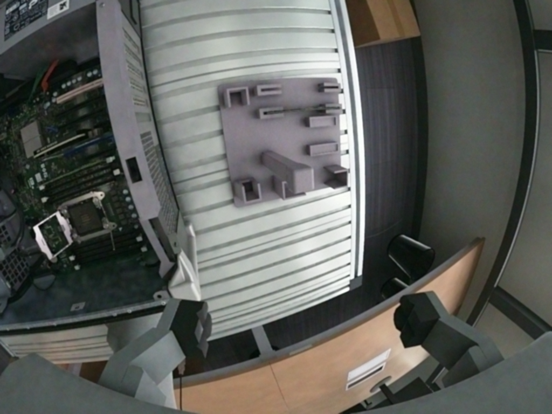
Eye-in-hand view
What is the direct line distance between the parts holder tray at [252, 136] and point [370, 139]? A rough figure will do. -> Around 124cm
Looking at this photo, what's the depth of the parts holder tray at [252, 136]? A rough figure will do. -> Around 38cm
Using depth, how far is point [481, 374] from point [373, 196]? A rough figure will do. -> Around 165cm
